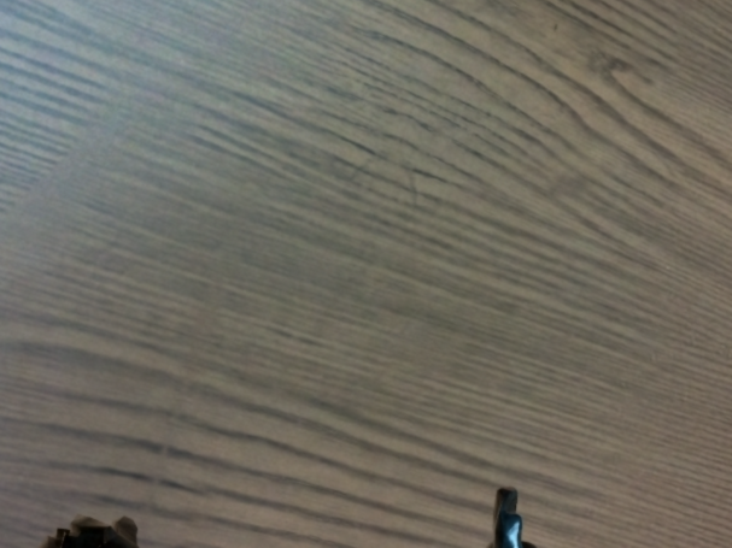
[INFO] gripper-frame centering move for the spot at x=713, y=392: right: 15 cm and down: 17 cm
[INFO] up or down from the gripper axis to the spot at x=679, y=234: down
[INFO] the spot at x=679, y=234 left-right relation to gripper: right
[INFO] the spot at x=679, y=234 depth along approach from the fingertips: 31 cm
